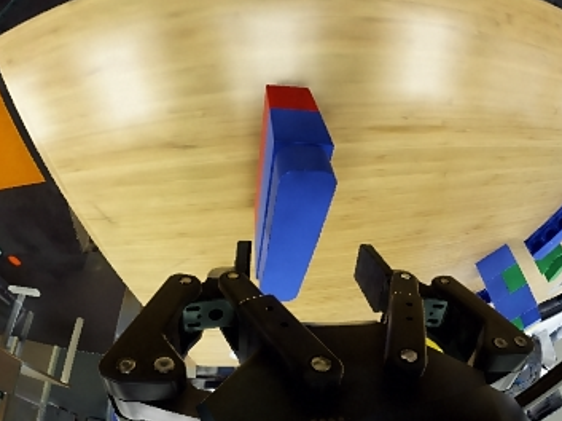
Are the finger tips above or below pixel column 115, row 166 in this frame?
Below.
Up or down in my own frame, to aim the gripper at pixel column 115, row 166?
Up.
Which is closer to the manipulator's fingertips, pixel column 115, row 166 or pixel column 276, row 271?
Pixel column 276, row 271.
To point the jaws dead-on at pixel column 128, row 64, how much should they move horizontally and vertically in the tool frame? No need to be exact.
0.12 m to the left / 0.12 m up.
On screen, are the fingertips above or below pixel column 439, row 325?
Above.
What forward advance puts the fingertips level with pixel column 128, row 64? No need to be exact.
0.05 m.
